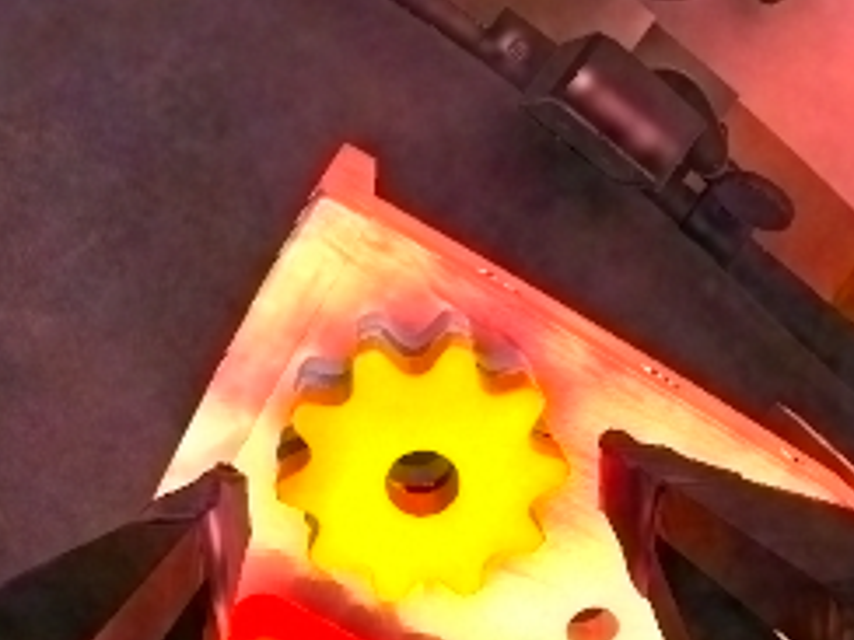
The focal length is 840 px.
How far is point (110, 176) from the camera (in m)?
0.269
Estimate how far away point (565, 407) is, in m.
0.170
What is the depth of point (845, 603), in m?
0.077
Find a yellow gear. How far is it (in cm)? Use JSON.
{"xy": [337, 438], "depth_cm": 14.8}
